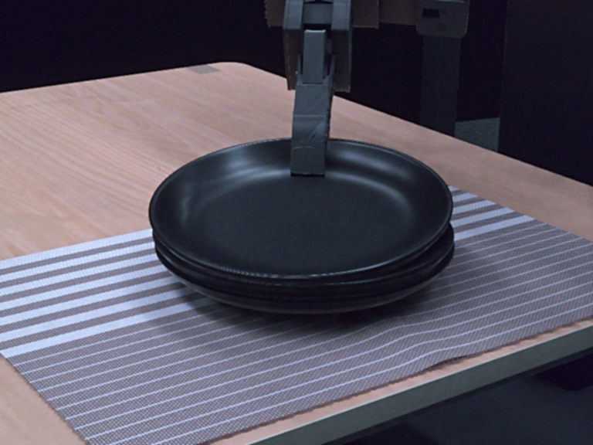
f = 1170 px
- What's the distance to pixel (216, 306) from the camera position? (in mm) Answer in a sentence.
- Measured from the camera, pixel (216, 306) is 786 millimetres away.
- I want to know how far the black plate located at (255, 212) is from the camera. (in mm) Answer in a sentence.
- Relative to the camera, the black plate located at (255, 212) sits at a depth of 833 millimetres.
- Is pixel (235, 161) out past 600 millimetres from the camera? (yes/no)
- yes
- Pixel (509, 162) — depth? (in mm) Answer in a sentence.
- The image puts pixel (509, 162) at a depth of 1100 millimetres.
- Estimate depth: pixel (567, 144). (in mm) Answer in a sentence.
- The camera sees pixel (567, 144) at a depth of 1243 millimetres.
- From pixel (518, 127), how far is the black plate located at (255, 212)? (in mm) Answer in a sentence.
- A straight line from pixel (518, 127) to the black plate located at (255, 212) would be 547 millimetres long.
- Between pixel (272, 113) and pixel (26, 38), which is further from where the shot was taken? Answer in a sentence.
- Given pixel (26, 38) and pixel (272, 113), the farther one from the lens is pixel (26, 38).
